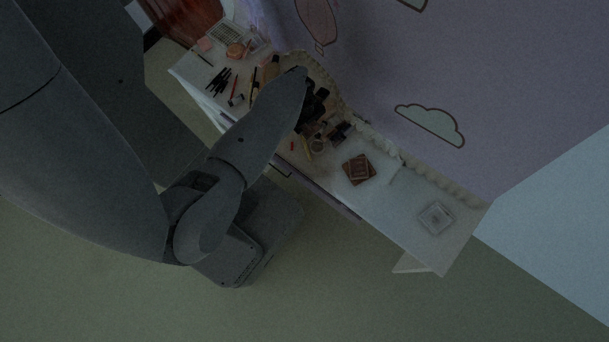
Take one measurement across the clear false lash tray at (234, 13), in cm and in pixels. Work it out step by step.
Actual size: about 16.7 cm
Opposite edges: (219, 44), (241, 5)
Apparent size = sqrt((241 - 219)^2 + (44 - 5)^2) = 45 px
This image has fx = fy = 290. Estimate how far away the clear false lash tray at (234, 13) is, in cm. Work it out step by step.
Distance from the camera = focal length * actual size / apparent size = 290 * 16.7 / 45 = 107.6 cm
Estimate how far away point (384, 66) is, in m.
0.694
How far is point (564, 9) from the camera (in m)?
0.406
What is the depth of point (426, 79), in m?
0.639
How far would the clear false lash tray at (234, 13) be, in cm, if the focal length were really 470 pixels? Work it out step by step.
Distance from the camera = focal length * actual size / apparent size = 470 * 16.7 / 45 = 174.4 cm
